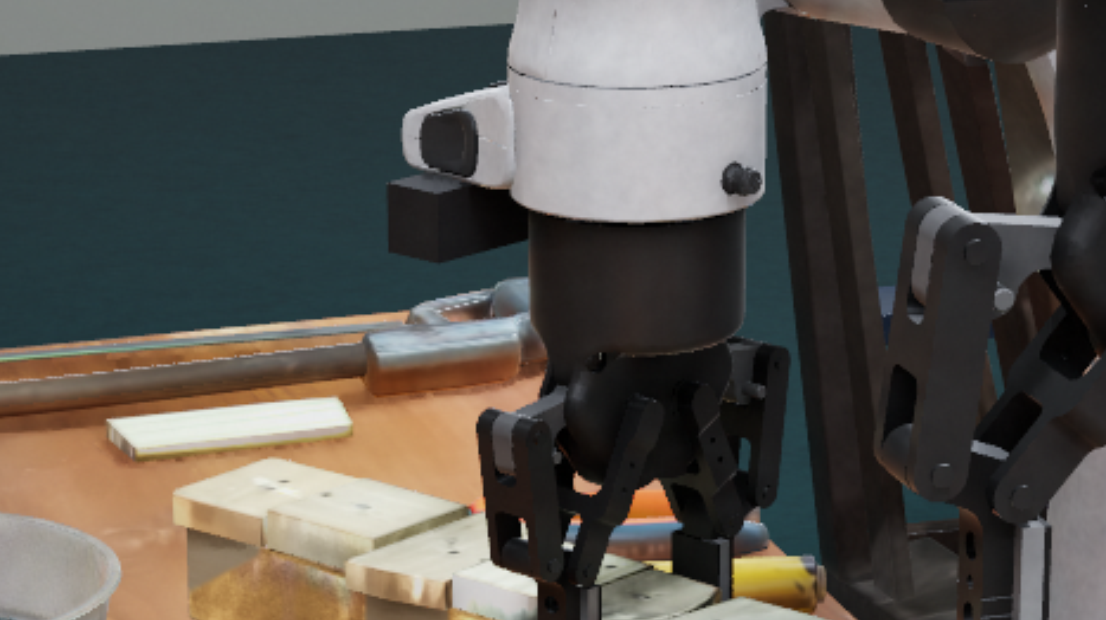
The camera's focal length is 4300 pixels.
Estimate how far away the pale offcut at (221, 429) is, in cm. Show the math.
Physical size ≈ 12.0 cm
Opposite edges: (111, 441), (350, 416)
Size in the image = √((350 - 111)² + (441 - 416)²) = 240 px
Distance from the camera = focal length × physical size / size in the image = 4300 × 12.0 / 240 = 215.0 cm
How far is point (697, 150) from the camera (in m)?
1.437
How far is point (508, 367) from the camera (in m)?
2.218
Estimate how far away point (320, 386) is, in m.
2.226
